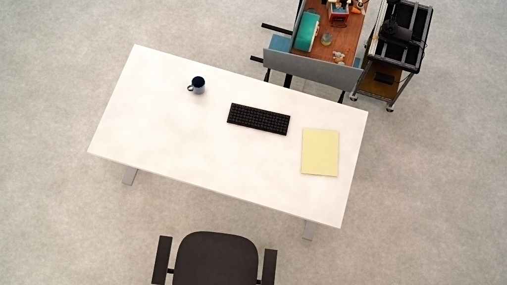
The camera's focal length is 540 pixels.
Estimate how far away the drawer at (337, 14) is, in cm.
344.6
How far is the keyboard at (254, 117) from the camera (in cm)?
320.4
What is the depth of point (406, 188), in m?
3.877
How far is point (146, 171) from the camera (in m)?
3.819
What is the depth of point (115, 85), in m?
4.048
